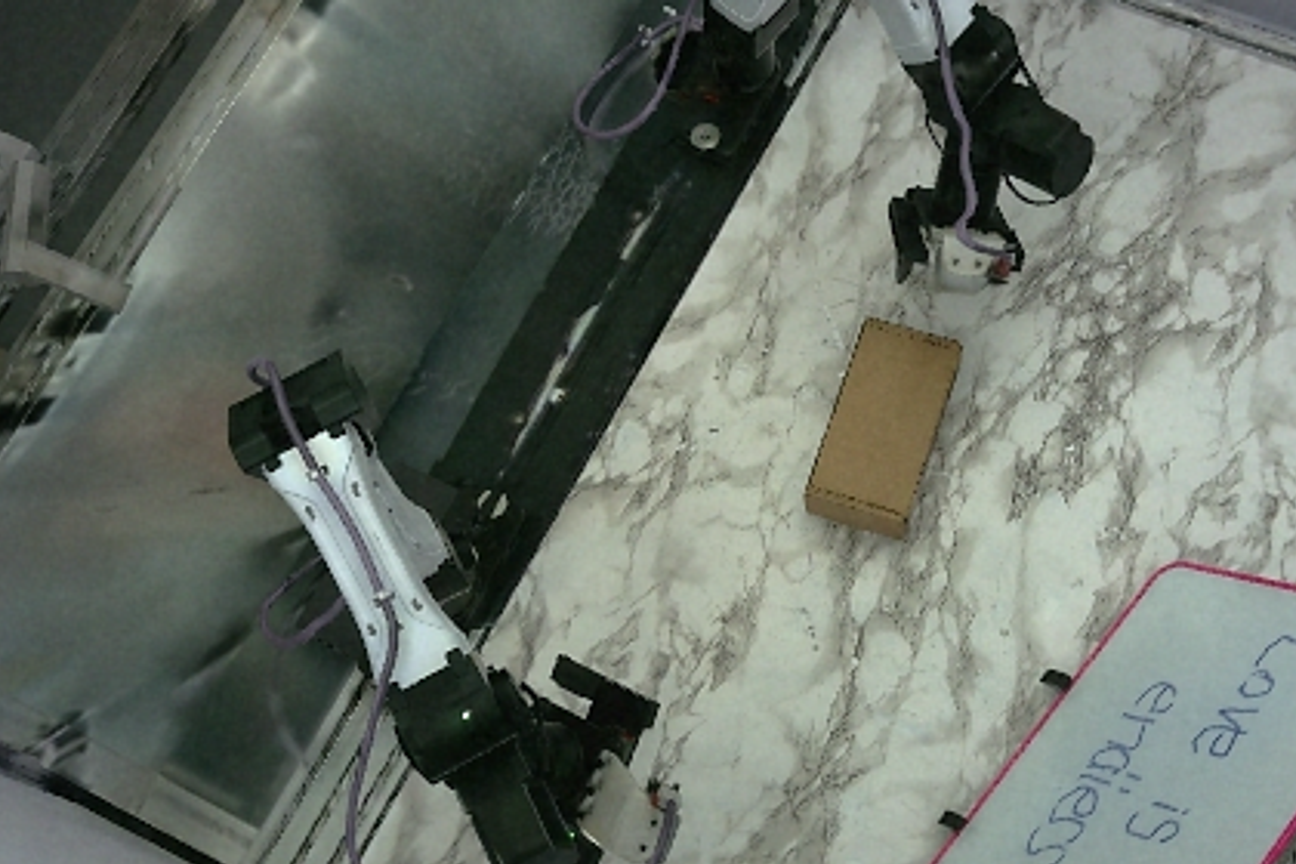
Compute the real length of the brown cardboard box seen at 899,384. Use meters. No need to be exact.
0.2 m
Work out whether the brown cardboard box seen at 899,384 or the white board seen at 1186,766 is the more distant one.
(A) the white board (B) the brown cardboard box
B
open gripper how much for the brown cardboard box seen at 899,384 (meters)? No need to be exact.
0.1 m
